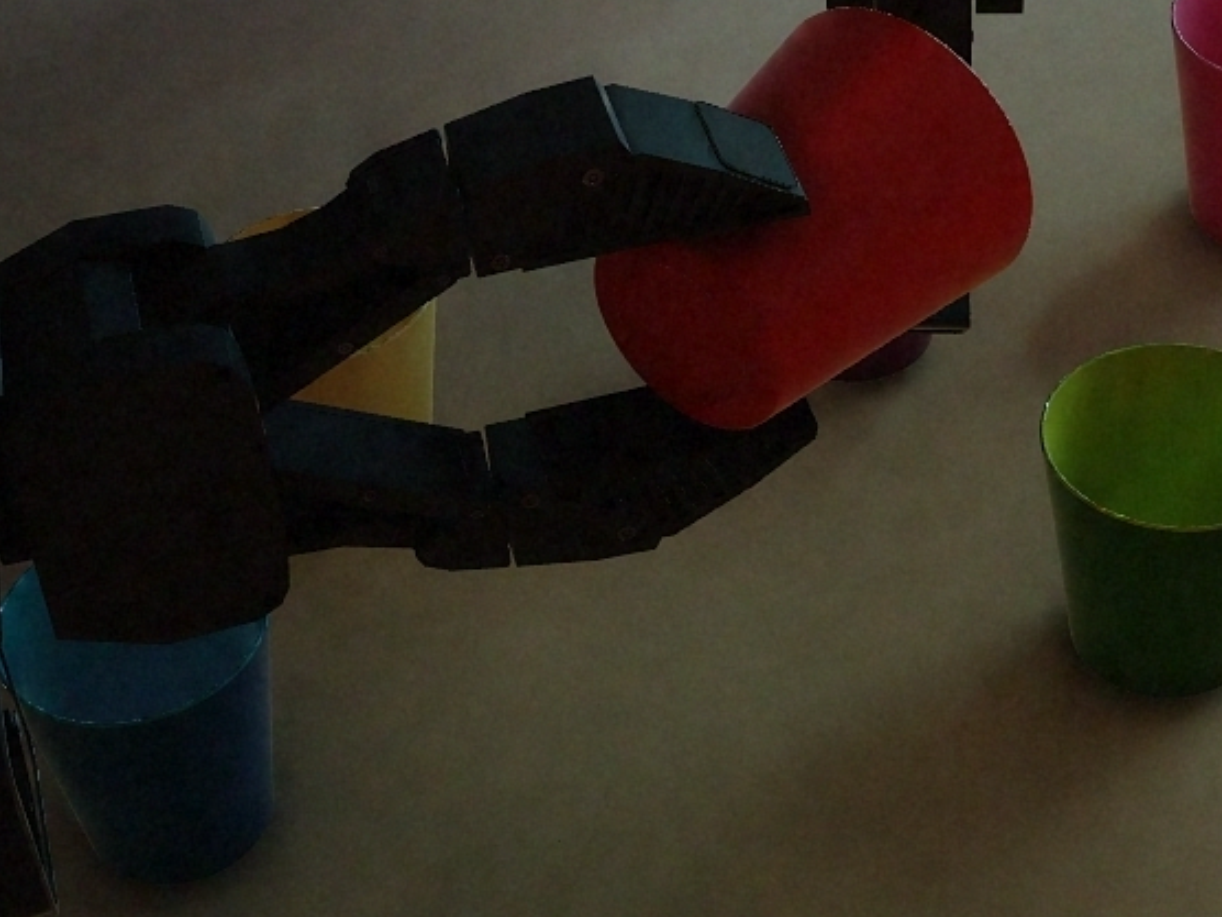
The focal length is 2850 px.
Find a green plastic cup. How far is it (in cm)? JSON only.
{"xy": [1163, 550], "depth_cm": 78.4}
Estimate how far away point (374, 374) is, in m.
0.866
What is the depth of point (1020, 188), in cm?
65.9
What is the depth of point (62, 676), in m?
0.816
